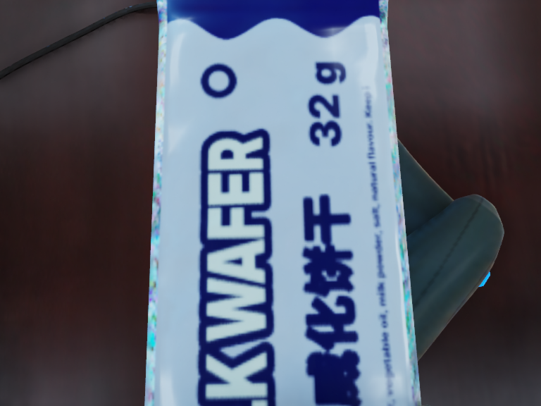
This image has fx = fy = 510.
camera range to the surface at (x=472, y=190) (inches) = 10.9
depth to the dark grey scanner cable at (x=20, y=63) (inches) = 11.4
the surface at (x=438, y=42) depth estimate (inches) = 11.8
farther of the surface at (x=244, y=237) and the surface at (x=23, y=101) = surface at (x=23, y=101)
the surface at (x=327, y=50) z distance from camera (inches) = 4.8
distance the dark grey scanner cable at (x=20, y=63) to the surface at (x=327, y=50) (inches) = 9.2
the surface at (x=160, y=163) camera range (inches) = 4.5
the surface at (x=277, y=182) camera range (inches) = 4.4
